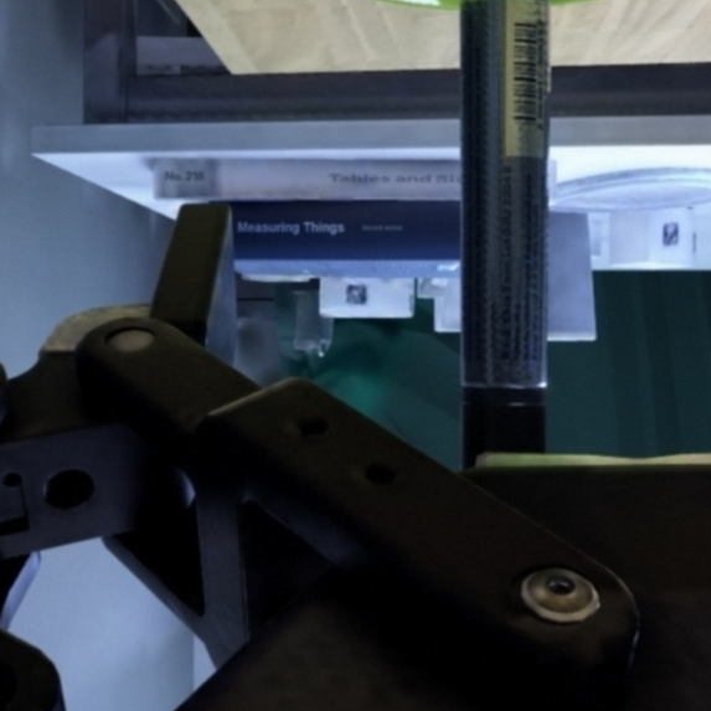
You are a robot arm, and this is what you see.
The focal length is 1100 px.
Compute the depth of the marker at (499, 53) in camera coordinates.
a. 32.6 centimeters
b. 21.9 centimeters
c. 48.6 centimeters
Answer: b.
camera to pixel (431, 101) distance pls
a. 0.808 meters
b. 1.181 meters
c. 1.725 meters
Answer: a.
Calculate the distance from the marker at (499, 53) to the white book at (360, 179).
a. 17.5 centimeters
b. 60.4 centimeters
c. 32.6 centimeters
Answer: b.
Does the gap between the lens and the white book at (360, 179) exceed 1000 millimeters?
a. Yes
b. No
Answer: b.
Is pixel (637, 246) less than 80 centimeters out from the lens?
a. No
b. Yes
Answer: a.
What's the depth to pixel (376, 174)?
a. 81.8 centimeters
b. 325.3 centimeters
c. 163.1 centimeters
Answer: a.
